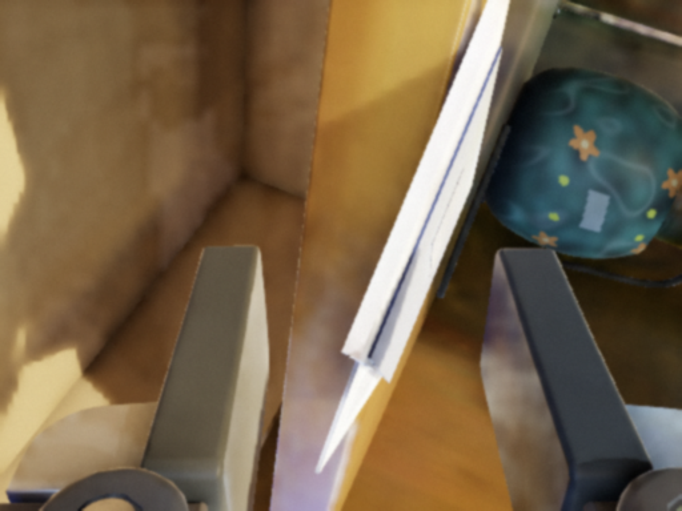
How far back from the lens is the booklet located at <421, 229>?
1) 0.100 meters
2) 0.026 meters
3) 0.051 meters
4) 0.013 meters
1
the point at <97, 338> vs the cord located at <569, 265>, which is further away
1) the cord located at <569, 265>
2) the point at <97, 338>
1
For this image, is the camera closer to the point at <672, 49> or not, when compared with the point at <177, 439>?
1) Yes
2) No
2
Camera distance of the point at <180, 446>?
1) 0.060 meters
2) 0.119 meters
1
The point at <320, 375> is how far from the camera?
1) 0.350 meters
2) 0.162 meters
2
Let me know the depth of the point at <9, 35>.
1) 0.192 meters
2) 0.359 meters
1
